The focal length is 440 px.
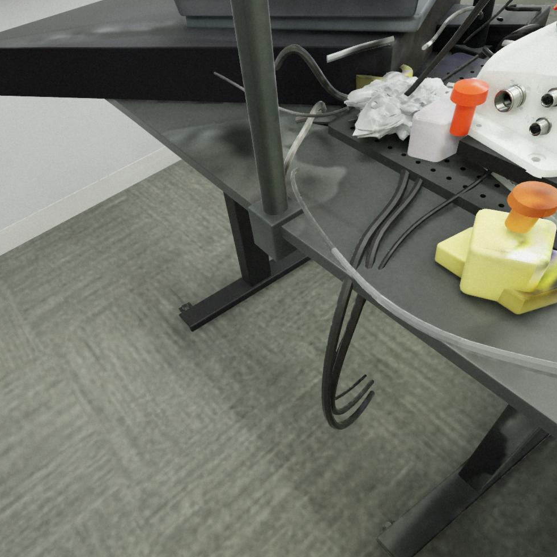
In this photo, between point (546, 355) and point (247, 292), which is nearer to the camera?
point (546, 355)

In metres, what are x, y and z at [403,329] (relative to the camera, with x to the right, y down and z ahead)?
(0.401, 0.164, 1.419)

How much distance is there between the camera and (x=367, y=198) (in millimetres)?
542

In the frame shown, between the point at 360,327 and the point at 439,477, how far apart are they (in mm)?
496

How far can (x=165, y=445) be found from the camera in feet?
4.057

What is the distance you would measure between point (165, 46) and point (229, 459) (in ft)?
3.267

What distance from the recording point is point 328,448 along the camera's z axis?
1190mm

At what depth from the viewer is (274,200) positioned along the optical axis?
1.666ft

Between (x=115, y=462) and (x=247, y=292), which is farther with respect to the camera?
(x=247, y=292)

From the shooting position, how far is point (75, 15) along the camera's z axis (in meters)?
0.818

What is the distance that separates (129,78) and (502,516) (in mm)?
1230

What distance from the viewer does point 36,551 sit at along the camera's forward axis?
3.555 ft

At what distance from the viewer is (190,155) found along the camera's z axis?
2.096 ft

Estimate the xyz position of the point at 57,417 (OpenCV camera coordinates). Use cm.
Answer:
(-67.6, 42.7, 132.4)

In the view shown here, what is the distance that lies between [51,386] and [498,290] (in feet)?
4.607

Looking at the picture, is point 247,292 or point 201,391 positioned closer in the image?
point 201,391

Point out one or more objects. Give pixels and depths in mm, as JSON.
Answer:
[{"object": "stop button box", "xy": [475, 255], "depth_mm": 390}]

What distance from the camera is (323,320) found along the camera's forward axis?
1470mm
